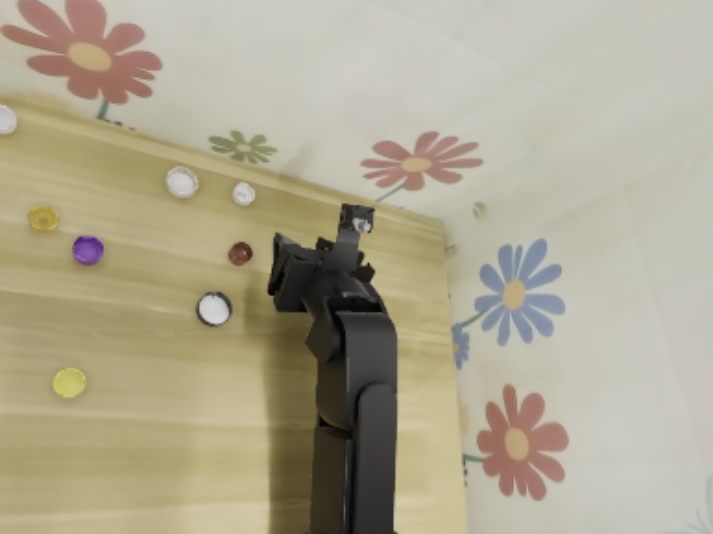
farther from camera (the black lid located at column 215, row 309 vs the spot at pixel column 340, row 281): The black lid located at column 215, row 309
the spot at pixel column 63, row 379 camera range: 48.0 cm
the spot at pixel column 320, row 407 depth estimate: 45.8 cm
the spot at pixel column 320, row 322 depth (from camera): 45.0 cm
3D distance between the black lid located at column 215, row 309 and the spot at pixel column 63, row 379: 18.5 cm
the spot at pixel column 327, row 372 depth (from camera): 44.9 cm
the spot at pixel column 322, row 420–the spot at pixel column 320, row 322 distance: 10.2 cm
